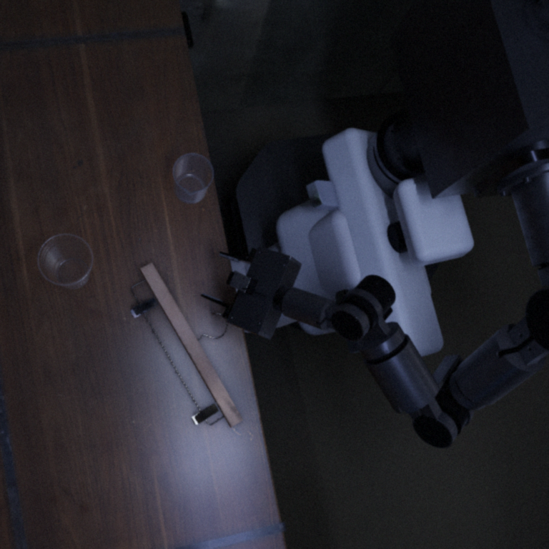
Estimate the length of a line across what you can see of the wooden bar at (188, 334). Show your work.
Actual size: about 35.5 cm
Edge pixels: (148, 263), (239, 422)
Size in the image = sqrt((239 - 148)^2 + (422 - 263)^2) = 183 px
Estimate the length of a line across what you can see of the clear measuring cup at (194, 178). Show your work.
Actual size: about 7.4 cm
Edge pixels: (173, 178), (212, 178)
Size in the image = 212 - 173 = 39 px
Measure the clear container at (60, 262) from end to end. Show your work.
Actual size: about 9.4 cm
Edge pixels: (38, 251), (91, 268)
Size in the image = sqrt((91 - 38)^2 + (268 - 251)^2) = 56 px
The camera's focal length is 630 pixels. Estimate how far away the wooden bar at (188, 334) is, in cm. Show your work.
Distance from the camera = focal length * actual size / size in the image = 630 * 35.5 / 183 = 122.2 cm
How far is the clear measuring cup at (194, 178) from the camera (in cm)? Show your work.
Distance from the camera = focal length * actual size / size in the image = 630 * 7.4 / 39 = 119.5 cm
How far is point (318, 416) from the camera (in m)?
2.14
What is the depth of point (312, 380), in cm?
215.7
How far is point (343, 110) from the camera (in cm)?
238.9
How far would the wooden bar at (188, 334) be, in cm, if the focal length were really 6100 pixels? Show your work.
Distance from the camera = focal length * actual size / size in the image = 6100 * 35.5 / 183 = 1183.3 cm
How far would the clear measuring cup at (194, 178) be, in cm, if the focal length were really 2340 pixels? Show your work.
Distance from the camera = focal length * actual size / size in the image = 2340 * 7.4 / 39 = 444.0 cm
